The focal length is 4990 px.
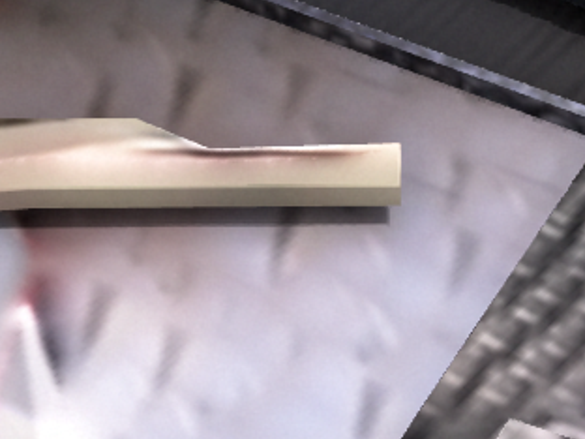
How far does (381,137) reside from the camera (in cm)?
54.1

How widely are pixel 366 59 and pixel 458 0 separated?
1.8 cm

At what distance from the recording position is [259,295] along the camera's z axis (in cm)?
52.7

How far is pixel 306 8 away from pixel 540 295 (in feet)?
0.156

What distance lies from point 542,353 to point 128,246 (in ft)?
0.154

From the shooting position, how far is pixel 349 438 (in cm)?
51.4

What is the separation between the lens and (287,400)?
51.7 cm

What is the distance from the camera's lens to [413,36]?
1.830 feet

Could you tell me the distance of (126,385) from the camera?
519 millimetres

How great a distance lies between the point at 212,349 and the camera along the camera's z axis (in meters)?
0.522

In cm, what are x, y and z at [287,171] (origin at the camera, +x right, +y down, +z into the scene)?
(-0.1, -0.5, 52.9)

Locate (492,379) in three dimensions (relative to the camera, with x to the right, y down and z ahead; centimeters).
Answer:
(2.1, 1.7, 51.6)

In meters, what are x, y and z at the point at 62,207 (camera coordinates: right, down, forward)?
(-0.024, -0.001, 0.531)

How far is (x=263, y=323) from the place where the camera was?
20.64 inches

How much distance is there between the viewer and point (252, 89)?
54.6 cm
